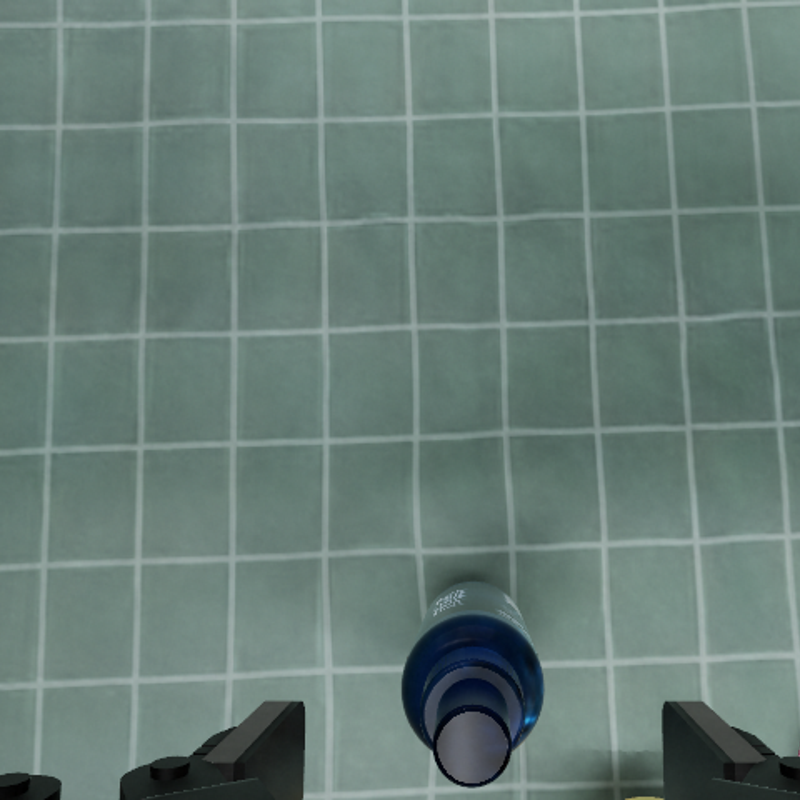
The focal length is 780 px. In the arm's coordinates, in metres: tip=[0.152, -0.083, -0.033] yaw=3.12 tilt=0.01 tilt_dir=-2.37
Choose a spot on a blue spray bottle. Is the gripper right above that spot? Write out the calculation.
Blue spray bottle: at (465, 614)
Where the gripper would land: (482, 723)
Gap right in the image ~ -0.004 m
Gap up in the image ~ 0.016 m
Image right, in the arm's axes = (cos(yaw), sin(yaw)) = (cos(3.12), sin(3.12)) = (-1.000, 0.022)
Image up, in the arm's axes = (-sin(yaw), cos(yaw)) = (-0.022, -1.000)
Move = gap right * image right + gap up * image up = -0.004 * (-1.000, 0.022) + 0.016 * (-0.022, -1.000) = (0.004, -0.016) m
Target = tip + move = (0.152, -0.083) + (0.004, -0.016) = (0.156, -0.099) m
Length of the move = sqrt(0.004**2 + (-0.016)**2) = 0.016 m
Lined up (within 0.02 m)? 0.016 < 0.02, so yes
